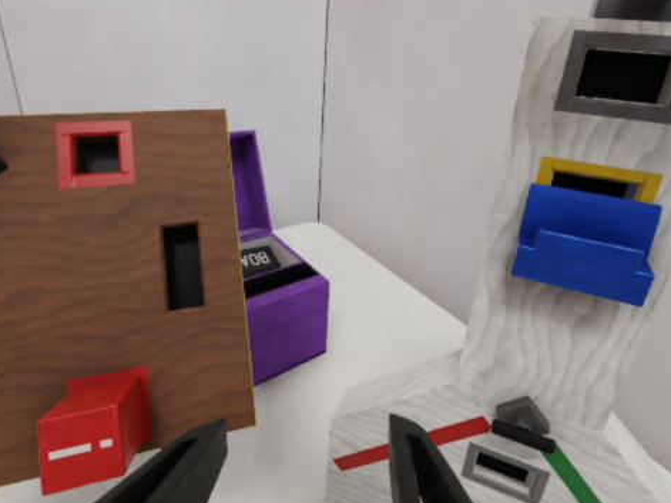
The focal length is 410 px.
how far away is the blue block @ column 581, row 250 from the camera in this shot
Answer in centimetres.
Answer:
Approx. 13.0 centimeters
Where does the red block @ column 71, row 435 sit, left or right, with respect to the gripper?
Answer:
Left
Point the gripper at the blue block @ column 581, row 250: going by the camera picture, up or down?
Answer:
Up
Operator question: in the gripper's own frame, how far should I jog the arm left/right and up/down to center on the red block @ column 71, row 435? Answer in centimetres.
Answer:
Left by 7.2 centimeters / down by 1.2 centimeters
